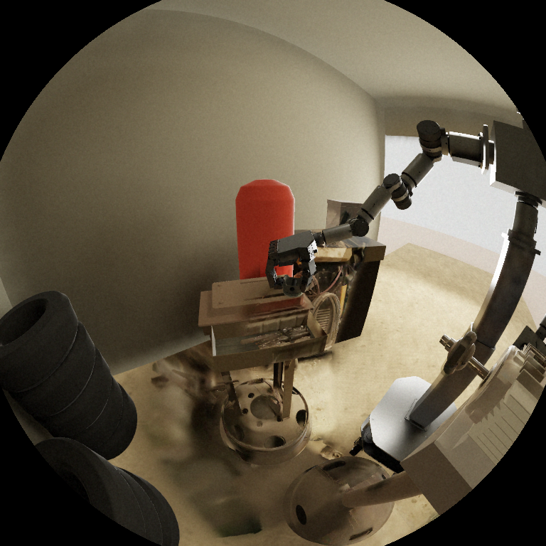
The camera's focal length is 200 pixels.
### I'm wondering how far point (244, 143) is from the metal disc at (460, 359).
6.1 feet

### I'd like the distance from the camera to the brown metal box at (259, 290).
2.3 feet

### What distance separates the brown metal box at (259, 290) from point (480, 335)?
2.9 feet

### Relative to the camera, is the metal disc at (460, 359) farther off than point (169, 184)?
No

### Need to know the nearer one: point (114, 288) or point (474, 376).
Point (474, 376)

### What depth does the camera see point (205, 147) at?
4.3 feet

